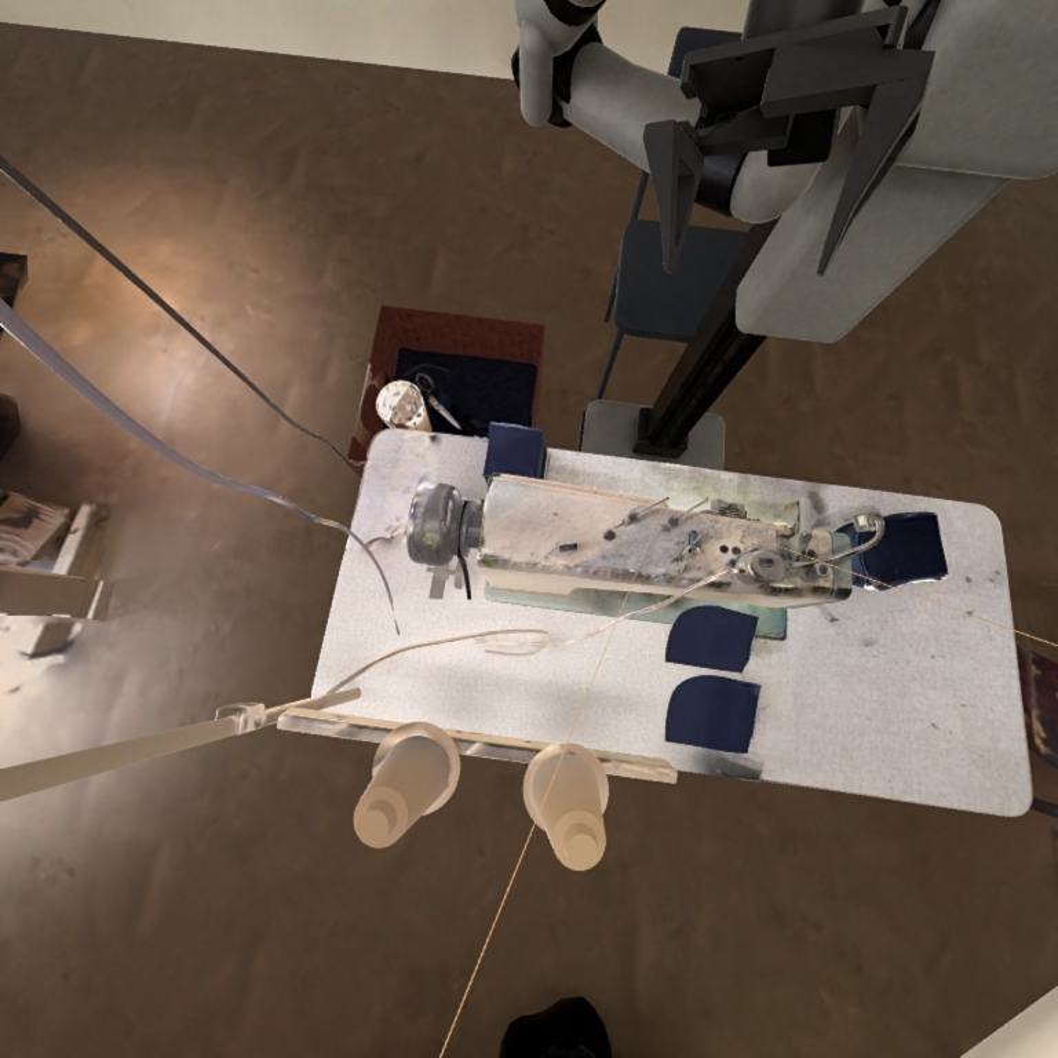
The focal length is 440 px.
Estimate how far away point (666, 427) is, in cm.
125.6
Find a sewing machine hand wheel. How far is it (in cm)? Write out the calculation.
Location: (433, 502)
Endpoints: (438, 566), (450, 485)
Apparent size = √((450 - 438)² + (566 - 485)²) = 82 px
Real size ≈ 10.7 cm
Depth = focal length × real size / apparent size = 440 × 10.7 / 82 = 57.4 cm
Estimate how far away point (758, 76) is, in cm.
25.0
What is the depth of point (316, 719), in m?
0.455
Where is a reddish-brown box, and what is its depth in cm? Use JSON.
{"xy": [480, 343], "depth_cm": 104.7}
